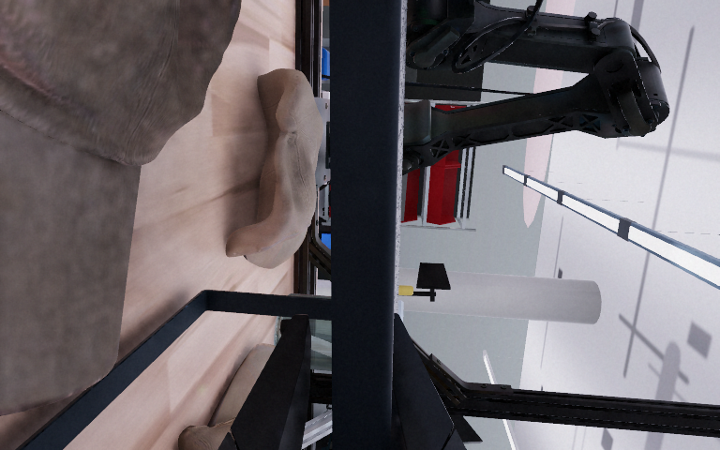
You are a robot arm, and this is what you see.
Question: depth of the black mesh shelf stand seen at (361, 45)
a) 7.6 centimetres
b) 4.3 centimetres
Answer: a

Question: depth of the beige hat seen at (285, 199)
a) 107.0 centimetres
b) 37.5 centimetres
c) 63.4 centimetres
d) 22.2 centimetres
Answer: b

Question: depth of point (417, 10)
a) 43.1 centimetres
b) 13.2 centimetres
c) 23.9 centimetres
Answer: a

